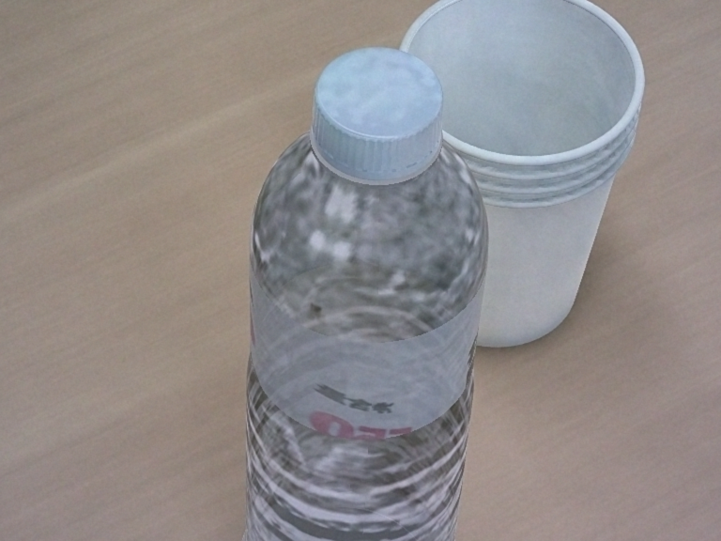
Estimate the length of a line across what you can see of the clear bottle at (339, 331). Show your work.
Actual size ≈ 5.9 cm
Opposite edges: (249, 329), (477, 335)
Apparent size = √((477 - 249)² + (335 - 329)²) = 228 px
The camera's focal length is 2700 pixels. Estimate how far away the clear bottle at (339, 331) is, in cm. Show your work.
Depth = focal length × actual size / apparent size = 2700 × 5.9 / 228 = 69.9 cm
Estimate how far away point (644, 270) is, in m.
0.891
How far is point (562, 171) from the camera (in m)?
0.791
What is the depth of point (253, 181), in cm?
90.9
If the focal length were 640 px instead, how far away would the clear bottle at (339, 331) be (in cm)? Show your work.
Depth = focal length × actual size / apparent size = 640 × 5.9 / 228 = 16.6 cm
